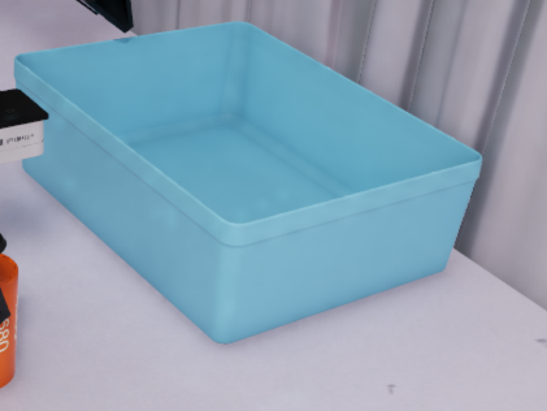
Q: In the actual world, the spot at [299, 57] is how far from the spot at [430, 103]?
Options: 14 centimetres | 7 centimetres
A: 14 centimetres
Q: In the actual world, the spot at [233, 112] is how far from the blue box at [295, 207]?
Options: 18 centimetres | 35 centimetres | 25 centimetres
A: 18 centimetres
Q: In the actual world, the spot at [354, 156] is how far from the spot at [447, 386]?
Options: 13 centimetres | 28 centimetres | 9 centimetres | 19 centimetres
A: 28 centimetres
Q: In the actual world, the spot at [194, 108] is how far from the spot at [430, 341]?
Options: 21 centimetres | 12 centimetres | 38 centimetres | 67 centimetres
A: 38 centimetres
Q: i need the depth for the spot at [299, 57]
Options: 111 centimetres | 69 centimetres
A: 111 centimetres
